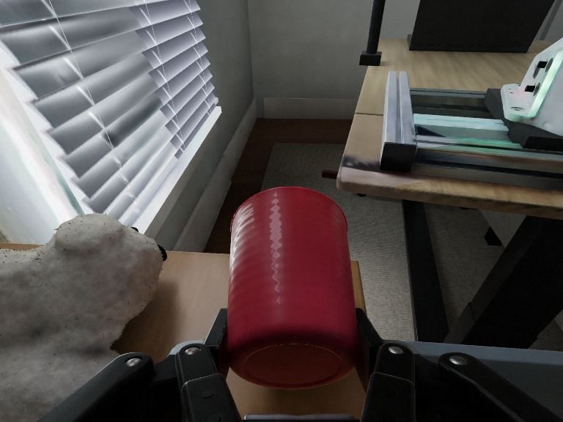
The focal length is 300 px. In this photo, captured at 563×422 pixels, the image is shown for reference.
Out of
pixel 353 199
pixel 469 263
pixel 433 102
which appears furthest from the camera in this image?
pixel 353 199

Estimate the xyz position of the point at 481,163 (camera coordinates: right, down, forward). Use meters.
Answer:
(0.246, -0.059, 0.365)

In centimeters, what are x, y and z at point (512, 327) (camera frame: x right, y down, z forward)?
(40.5, 20.4, 52.2)

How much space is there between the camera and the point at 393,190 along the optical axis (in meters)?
0.383

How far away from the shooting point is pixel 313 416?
8.0 centimetres

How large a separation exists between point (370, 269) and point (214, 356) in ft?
3.872

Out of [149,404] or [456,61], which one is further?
[456,61]

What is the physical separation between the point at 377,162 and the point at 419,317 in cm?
68.1

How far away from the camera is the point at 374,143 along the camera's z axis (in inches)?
18.82

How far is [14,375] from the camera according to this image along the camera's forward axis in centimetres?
13.9

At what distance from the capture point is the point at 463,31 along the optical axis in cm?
96.2

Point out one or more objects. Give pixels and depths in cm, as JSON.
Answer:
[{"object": "red cup", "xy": [306, 323], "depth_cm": 11.0}]

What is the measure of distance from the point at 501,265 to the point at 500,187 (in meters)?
0.192

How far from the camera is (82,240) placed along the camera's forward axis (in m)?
0.147

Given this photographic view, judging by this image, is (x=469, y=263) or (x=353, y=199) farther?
(x=353, y=199)

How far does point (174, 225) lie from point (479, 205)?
38.01 inches

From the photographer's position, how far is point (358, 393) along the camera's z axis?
0.162 m

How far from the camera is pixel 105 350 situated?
0.164m
